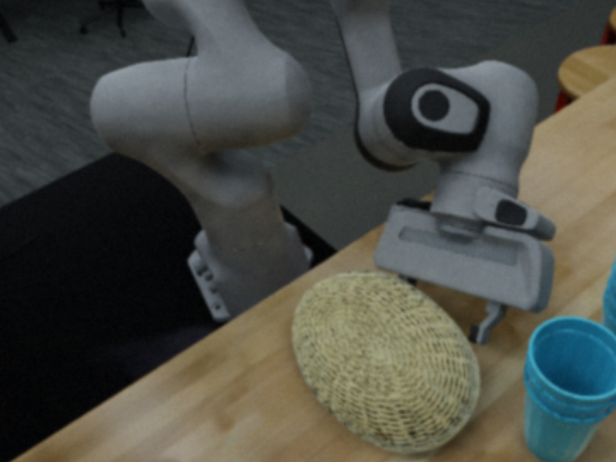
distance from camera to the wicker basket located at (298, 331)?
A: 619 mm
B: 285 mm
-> A: 619 mm
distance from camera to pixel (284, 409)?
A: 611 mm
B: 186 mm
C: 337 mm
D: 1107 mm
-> A: 611 mm
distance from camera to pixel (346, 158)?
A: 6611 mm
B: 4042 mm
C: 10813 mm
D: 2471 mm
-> D: 2471 mm
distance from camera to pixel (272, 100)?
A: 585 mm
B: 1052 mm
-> A: 585 mm
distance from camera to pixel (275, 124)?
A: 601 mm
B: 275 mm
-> A: 601 mm
